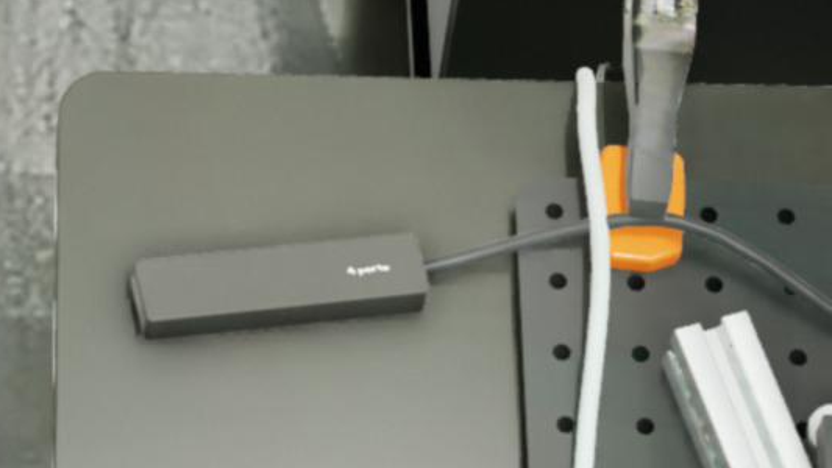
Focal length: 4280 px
> Estimate how far from the lens the usb hub seen at x=294, y=280 is. Report lengths in m. A rough figure will do.
1.4 metres
> Roughly how long would you say the usb hub seen at x=294, y=280 is? Report lengths in m. A rough figure will do.
0.1 metres
